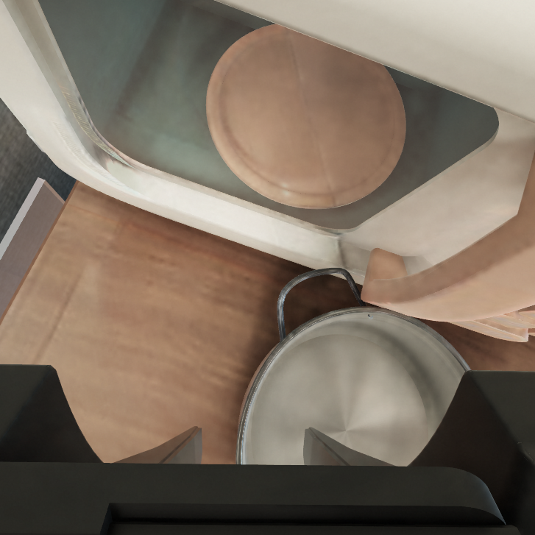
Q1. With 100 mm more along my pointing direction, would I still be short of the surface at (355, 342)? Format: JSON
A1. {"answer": false}

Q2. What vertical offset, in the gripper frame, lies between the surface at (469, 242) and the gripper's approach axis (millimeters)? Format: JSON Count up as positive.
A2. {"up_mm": 61}

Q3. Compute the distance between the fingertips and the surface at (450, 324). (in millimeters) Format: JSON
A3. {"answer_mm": 113}

